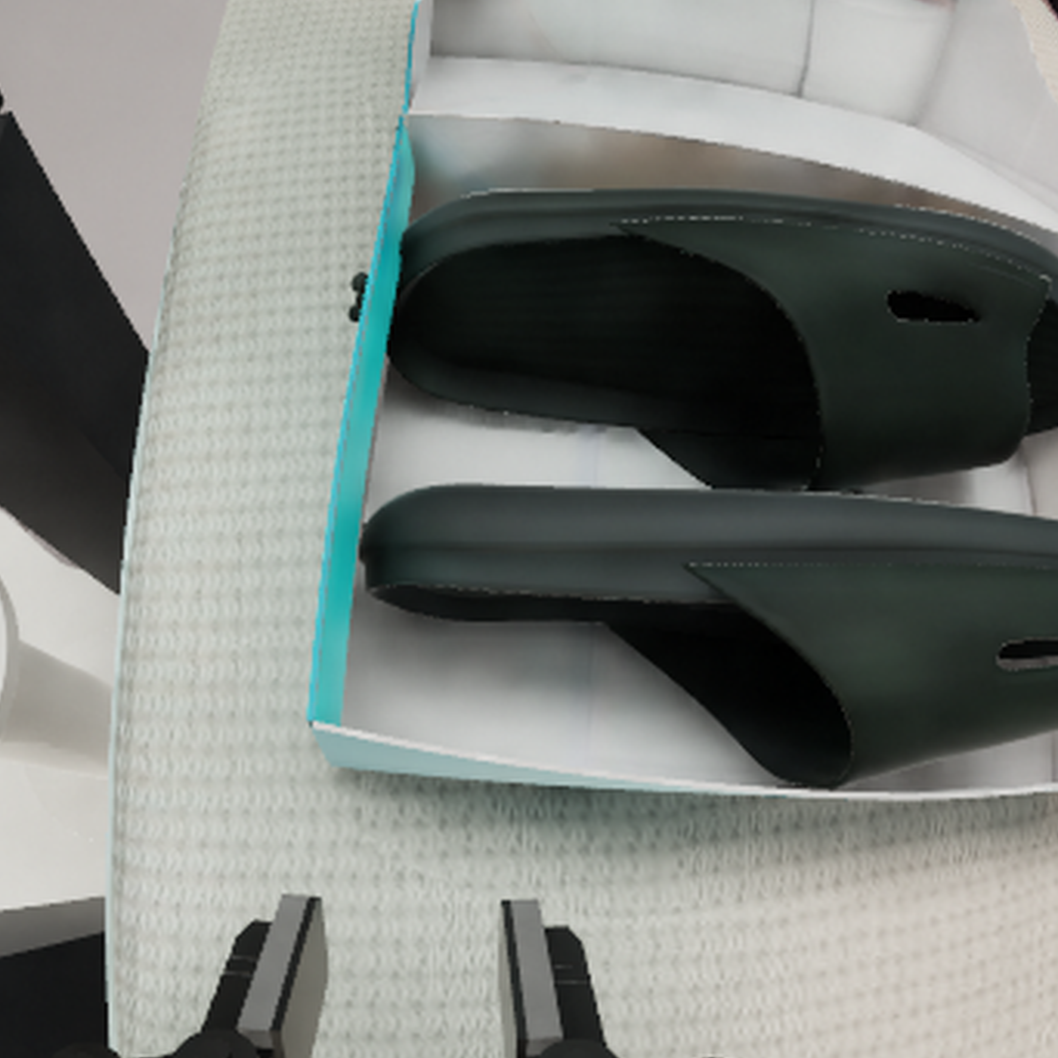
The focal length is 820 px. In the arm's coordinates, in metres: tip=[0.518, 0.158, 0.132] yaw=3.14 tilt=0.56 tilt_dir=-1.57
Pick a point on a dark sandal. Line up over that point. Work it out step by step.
Dark sandal: pixel (858, 335)
Going straight down, the gripper lands at: (433, 891)
Error right in the image ≈ 0.136 m
Error up in the image ≈ 0.166 m
Image right, in the arm's axes = (cos(yaw), sin(yaw)) = (cos(3.14), sin(3.14)) = (-1.000, 0.002)
Image up, in the arm's axes = (-sin(yaw), cos(yaw)) = (-0.002, -1.000)
Move = error right * image right + error up * image up = 0.136 * (-1.000, 0.002) + 0.166 * (-0.002, -1.000) = (-0.136, -0.166) m
New position = tip + move = (0.518, 0.158) + (-0.136, -0.166) = (0.382, -0.008) m
Distance to move = sqrt((-0.136)^2 + (-0.166)^2) = 0.215 m
Lined up before the move (within 0.02 m)? 0.215 >= 0.02, so no
